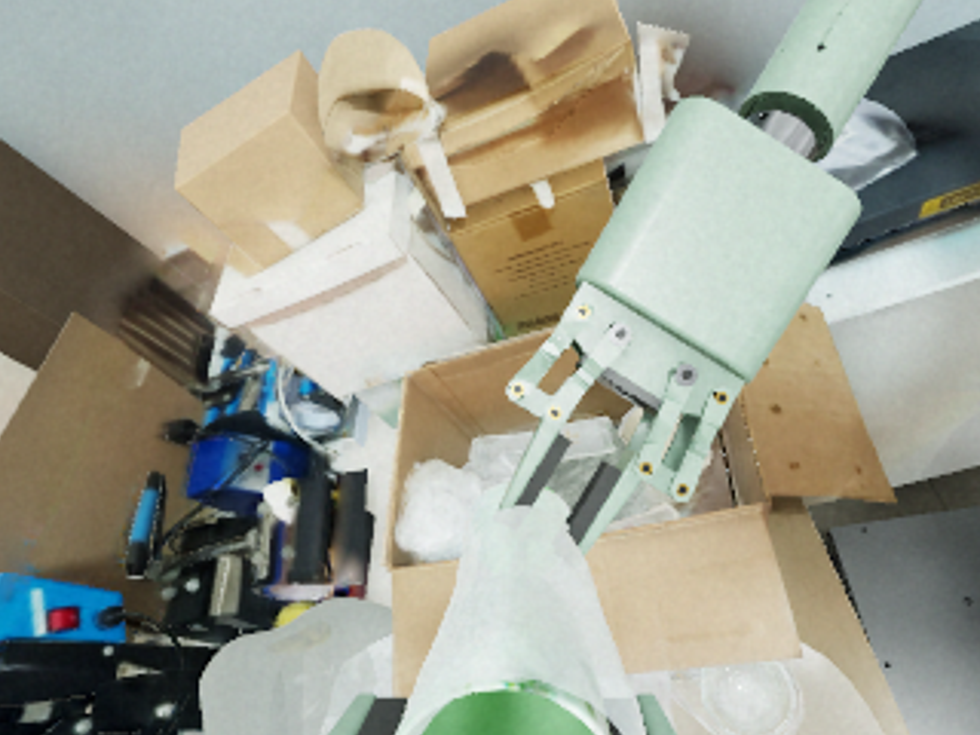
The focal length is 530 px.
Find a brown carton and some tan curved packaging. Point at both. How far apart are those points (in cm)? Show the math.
Brown carton: at (546, 96), depth ≈ 57.7 cm
Tan curved packaging: at (378, 111), depth ≈ 62.6 cm
Gap across the image ≈ 19.8 cm
Depth gap = 62.6 − 57.7 = 4.9 cm
Distance = √(gap across the image² + depth gap²) = √(19.8² + 4.9²) = 20.4 cm
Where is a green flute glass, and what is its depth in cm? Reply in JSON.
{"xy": [500, 730], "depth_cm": 16.3}
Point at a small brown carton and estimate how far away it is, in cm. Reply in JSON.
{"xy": [252, 142], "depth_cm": 56.3}
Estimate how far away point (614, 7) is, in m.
0.60
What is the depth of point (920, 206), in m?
0.70
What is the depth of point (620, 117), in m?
0.62
